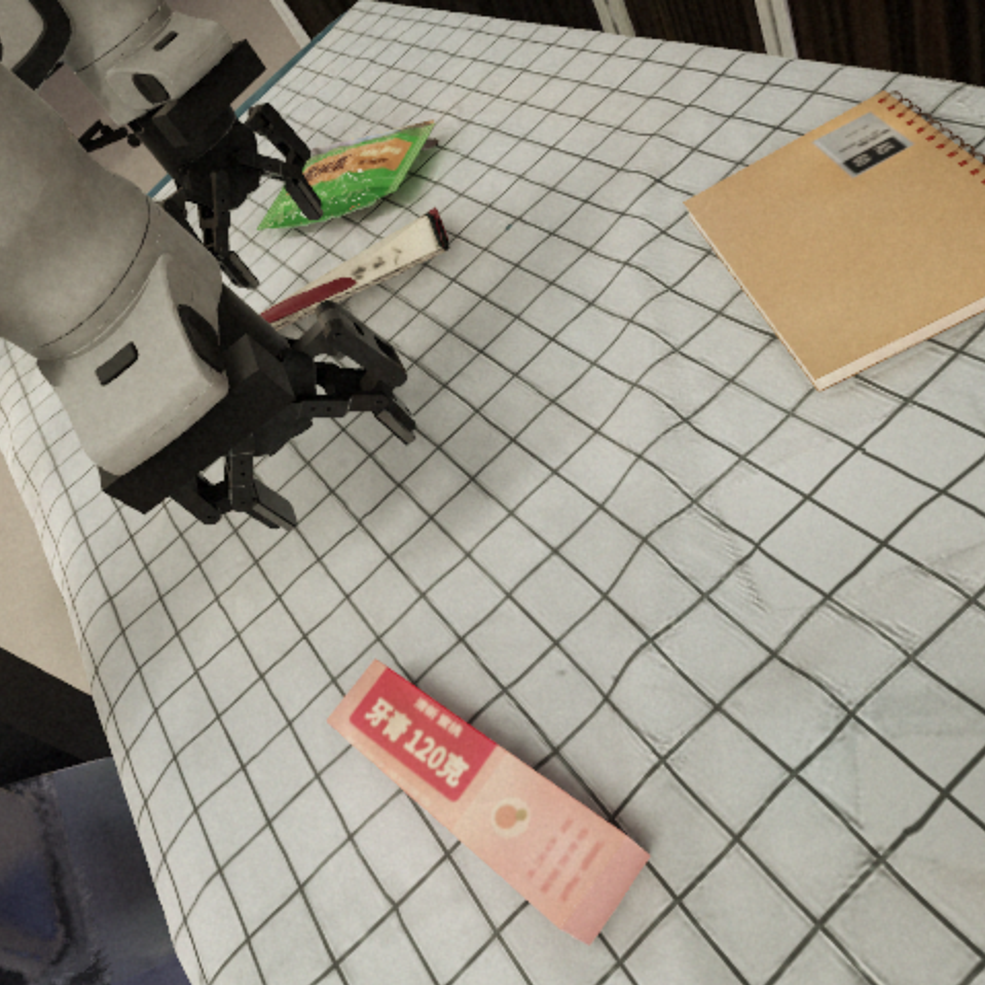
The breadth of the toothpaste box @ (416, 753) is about 4.7 centimeters.
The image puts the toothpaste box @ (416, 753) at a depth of 46.7 centimeters.
